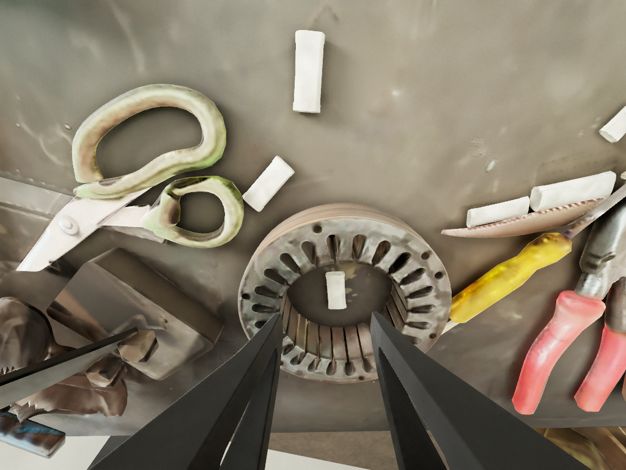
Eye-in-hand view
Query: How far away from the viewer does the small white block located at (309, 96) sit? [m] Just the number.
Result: 0.11
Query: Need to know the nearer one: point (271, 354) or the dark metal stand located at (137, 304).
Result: point (271, 354)
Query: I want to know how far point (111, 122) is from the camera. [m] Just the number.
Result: 0.11
